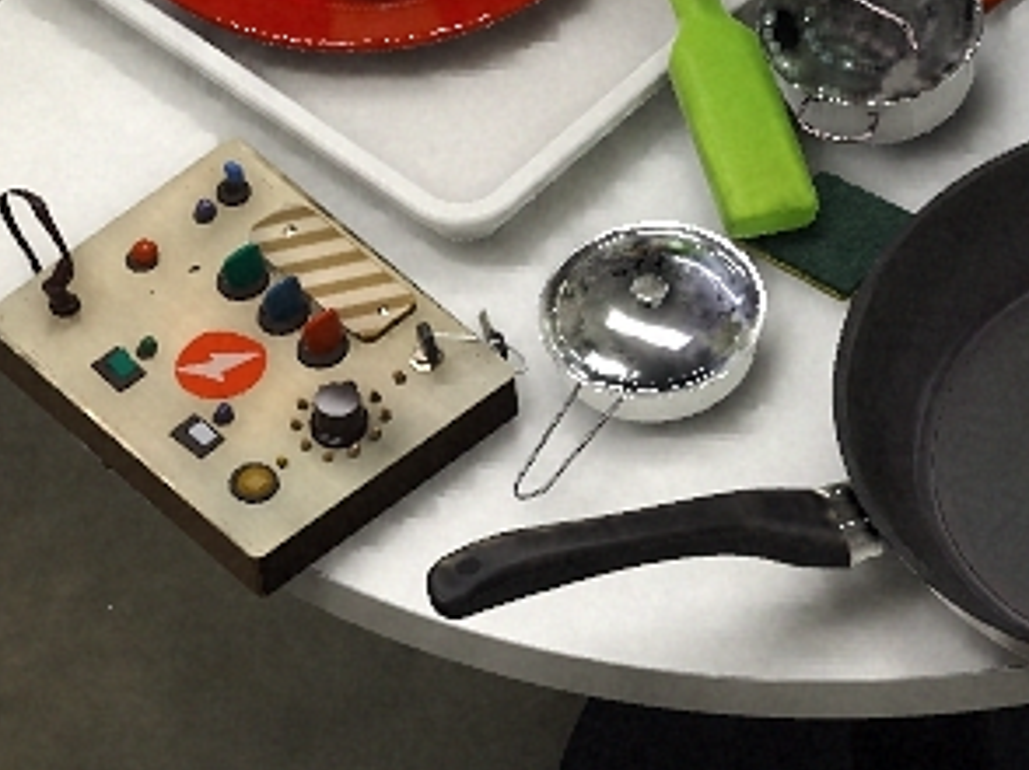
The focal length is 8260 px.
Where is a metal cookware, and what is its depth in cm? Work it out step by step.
Position in the image: (680, 323)
Edges: (543, 308), (759, 308)
Size in pixels = 759 - 543 = 216 px
Physical size: about 9.5 cm
Depth = focal length * physical size / size in pixels = 8260 * 9.5 / 216 = 363.3 cm
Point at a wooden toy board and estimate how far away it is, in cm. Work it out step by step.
Position in the image: (274, 372)
Edges: (114, 468), (334, 217)
Size in pixels = sqrt((334 - 114)^2 + (468 - 217)^2) = 334 px
Physical size: about 15.5 cm
Depth = focal length * physical size / size in pixels = 8260 * 15.5 / 334 = 383.3 cm
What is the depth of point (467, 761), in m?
4.440
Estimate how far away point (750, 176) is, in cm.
367.3
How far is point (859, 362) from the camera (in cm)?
359.0
